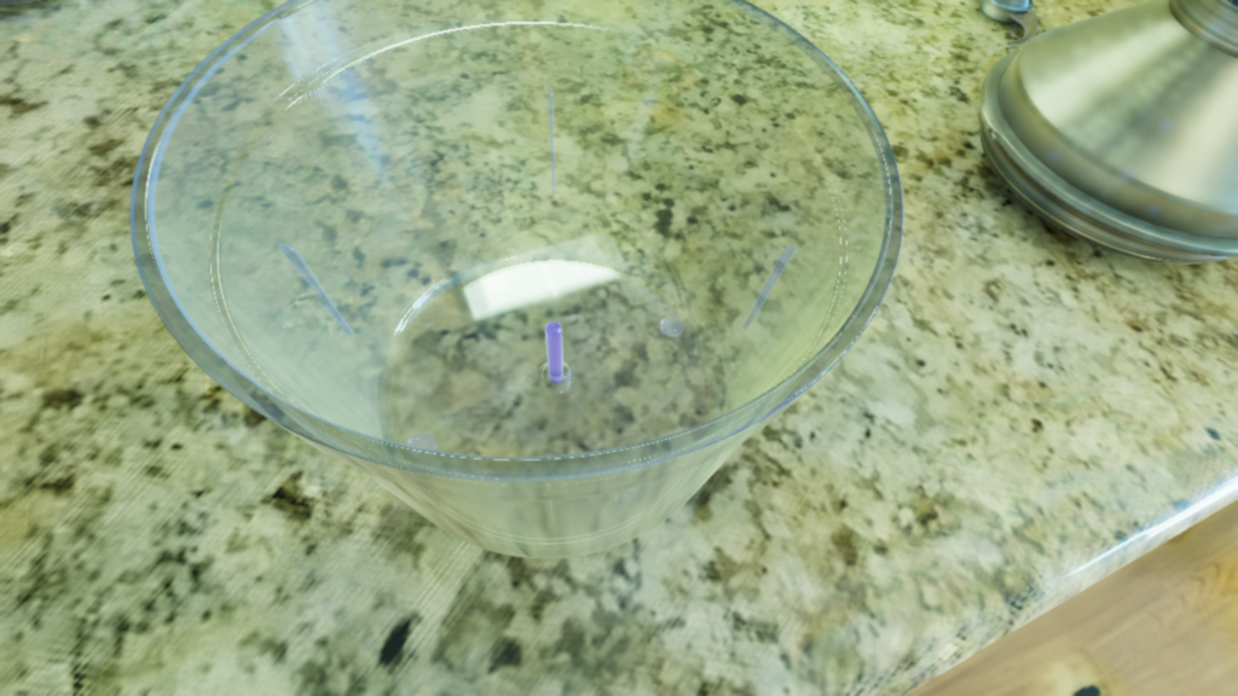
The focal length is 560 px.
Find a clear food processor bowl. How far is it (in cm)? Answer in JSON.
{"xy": [455, 170], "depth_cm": 17.7}
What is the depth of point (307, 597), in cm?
15.5
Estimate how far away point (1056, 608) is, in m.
1.042
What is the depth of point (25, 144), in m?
0.236
